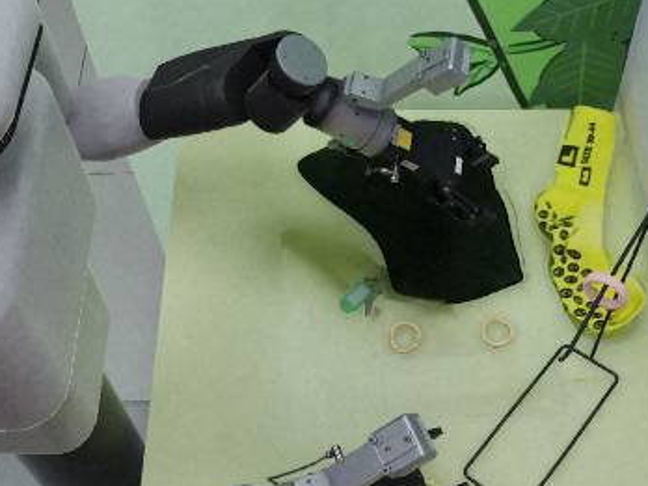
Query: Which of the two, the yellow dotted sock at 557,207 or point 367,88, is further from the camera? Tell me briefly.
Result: Probably the yellow dotted sock at 557,207.
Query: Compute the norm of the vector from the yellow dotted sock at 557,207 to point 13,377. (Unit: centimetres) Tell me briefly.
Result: About 76.5 centimetres, straight-line.
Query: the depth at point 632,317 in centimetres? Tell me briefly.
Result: The camera is 121.1 centimetres from point 632,317.
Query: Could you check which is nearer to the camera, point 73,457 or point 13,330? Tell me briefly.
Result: Pretty sure it's point 13,330.
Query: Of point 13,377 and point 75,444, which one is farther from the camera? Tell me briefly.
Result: That would be point 75,444.
